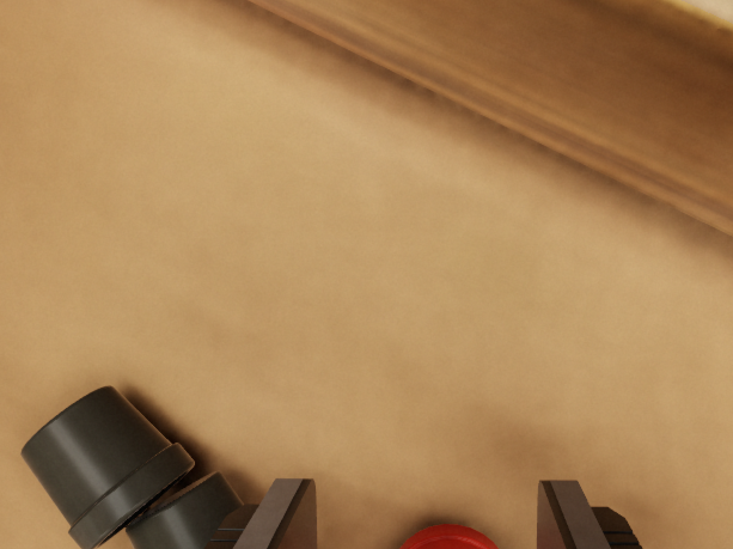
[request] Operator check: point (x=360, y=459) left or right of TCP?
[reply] Left
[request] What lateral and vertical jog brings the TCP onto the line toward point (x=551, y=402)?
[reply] 2.9 cm right; 1.1 cm up
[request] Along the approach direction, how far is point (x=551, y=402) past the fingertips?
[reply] About 5.1 cm
